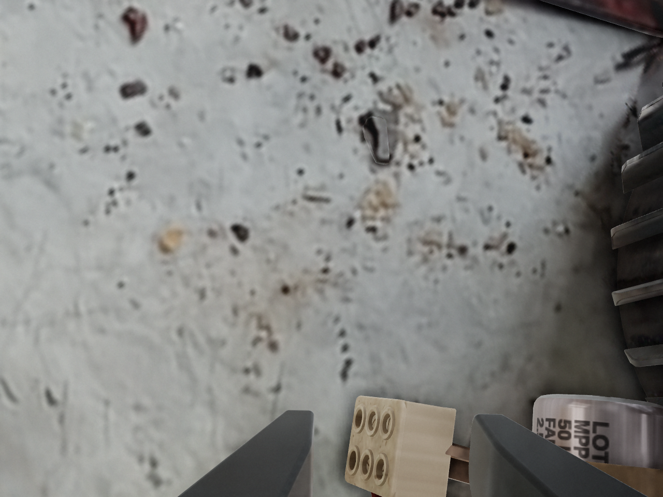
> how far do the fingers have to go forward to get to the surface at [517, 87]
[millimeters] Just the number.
104
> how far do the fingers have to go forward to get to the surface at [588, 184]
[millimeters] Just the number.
97
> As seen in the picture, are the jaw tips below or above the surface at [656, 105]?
below
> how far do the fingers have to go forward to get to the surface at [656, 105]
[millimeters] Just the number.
84
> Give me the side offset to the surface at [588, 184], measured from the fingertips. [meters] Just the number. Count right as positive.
0.059
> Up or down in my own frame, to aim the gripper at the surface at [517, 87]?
up
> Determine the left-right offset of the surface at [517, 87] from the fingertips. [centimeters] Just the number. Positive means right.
4.1
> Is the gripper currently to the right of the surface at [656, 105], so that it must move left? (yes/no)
no
